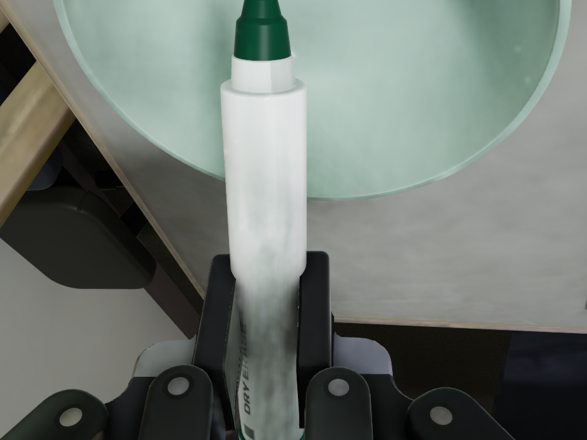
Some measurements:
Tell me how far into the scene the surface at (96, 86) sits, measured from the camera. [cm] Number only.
20.1

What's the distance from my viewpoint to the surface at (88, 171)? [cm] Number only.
170.6

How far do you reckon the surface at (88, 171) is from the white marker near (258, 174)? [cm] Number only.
169.4

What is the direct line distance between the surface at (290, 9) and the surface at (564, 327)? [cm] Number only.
35.0

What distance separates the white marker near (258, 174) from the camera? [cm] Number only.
12.2

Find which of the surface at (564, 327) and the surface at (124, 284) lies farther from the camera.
surface at (124, 284)

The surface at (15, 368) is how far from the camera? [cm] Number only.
146.0

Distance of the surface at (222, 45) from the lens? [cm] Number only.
24.3

